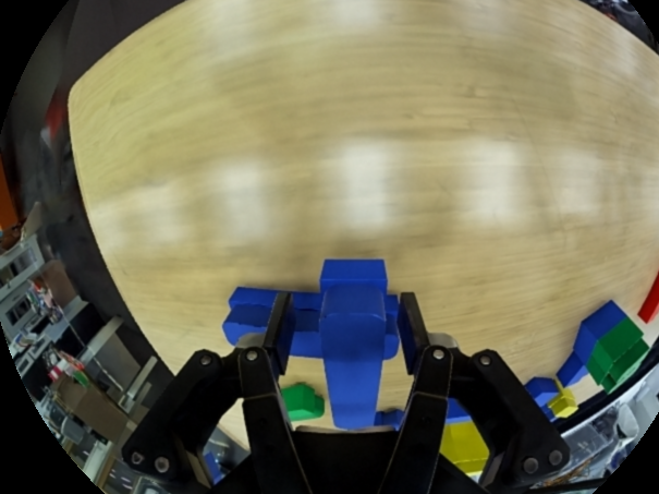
How far across, left or right, is point column 208, row 113 from the jaws in millimeters?
left by 91 mm
Looking at this photo, what's the depth of point column 155, row 192 in millimeters?
155 mm
Report point column 155, row 192's offset above or below the gripper's aim line in the gripper's frame. Report lengths in millimeters.
up by 54 mm
Does reaching point column 155, row 192 mean moving the hand left or right?
left
In which direction and by how much should the end effector translate sideways to align with point column 337, row 139 in millimeters?
left by 6 mm
Robot self-check: advance 90 mm in gripper direction; still short of point column 208, row 113? True or false?
false
